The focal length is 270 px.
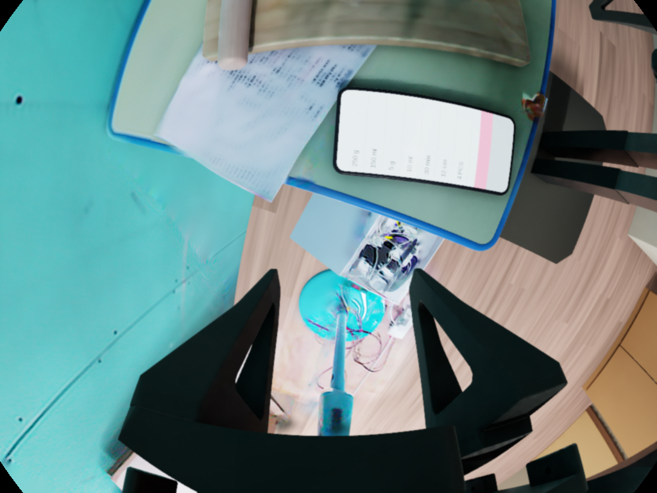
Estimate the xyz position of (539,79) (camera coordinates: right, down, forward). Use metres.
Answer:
(0.208, -0.164, 0.173)

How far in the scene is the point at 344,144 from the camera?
0.210 meters

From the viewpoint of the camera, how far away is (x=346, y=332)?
3.710ft

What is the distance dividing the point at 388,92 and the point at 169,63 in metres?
0.224

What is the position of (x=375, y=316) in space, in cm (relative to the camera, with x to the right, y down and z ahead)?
(19.8, 29.3, 110.0)

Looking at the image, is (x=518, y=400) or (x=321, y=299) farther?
(x=321, y=299)

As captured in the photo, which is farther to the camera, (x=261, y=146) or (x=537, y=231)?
(x=537, y=231)

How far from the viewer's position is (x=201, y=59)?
19.4cm

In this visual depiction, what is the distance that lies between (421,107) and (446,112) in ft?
0.073

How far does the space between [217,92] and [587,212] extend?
1.141 metres

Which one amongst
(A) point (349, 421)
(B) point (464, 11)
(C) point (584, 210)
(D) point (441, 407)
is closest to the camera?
(D) point (441, 407)

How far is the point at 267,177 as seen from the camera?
0.231 m

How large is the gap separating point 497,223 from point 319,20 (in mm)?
242

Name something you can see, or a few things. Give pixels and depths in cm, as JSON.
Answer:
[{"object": "printed paper sheet", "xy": [254, 148], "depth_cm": 22.3}, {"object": "rolling pin", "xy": [236, 32], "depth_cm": 15.5}, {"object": "smartphone", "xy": [378, 133], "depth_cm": 20.4}]

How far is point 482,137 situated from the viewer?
194mm

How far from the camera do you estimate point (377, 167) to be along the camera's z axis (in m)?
0.213

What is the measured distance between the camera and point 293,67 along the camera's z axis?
0.197 m

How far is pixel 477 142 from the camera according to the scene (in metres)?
0.196
